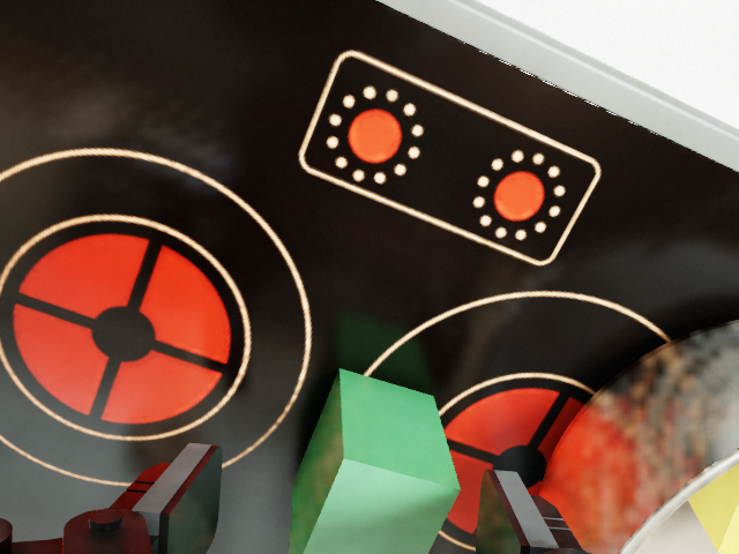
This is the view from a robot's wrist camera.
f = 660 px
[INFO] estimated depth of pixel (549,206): 15.8cm
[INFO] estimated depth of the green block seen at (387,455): 14.2cm
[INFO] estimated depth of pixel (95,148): 14.6cm
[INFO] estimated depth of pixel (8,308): 15.8cm
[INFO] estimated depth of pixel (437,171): 15.3cm
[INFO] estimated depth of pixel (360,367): 17.0cm
